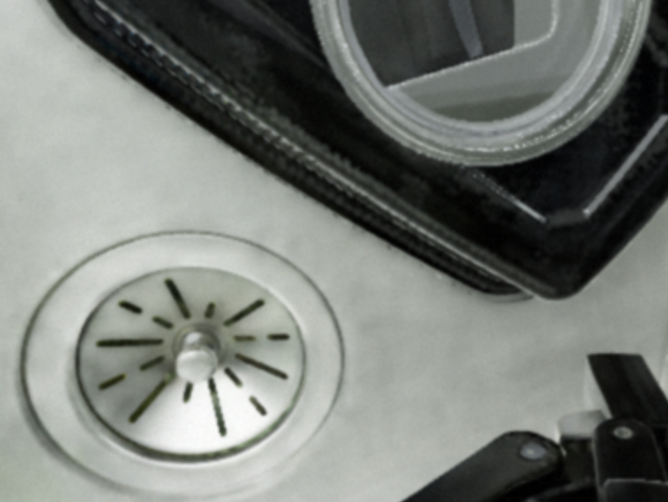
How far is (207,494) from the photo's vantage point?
291 mm

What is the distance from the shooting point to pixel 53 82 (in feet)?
0.75

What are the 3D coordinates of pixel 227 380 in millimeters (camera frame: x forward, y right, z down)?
(294, -43, 56)

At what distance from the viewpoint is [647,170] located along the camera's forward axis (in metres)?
0.20

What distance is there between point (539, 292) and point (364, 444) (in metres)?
0.12

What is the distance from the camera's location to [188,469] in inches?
11.30

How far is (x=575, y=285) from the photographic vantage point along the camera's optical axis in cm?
21.7

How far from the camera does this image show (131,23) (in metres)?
0.18

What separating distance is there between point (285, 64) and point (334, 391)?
0.491ft

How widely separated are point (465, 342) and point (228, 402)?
104mm

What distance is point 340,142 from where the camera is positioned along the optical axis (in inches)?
7.48

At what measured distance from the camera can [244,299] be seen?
0.28 metres

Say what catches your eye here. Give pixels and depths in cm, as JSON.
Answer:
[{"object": "sink strainer basket", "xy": [179, 368], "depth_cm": 27.4}]

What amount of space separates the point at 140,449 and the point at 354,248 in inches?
4.76

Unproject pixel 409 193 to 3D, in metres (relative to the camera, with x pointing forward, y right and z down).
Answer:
(0.198, 0.024, -0.017)
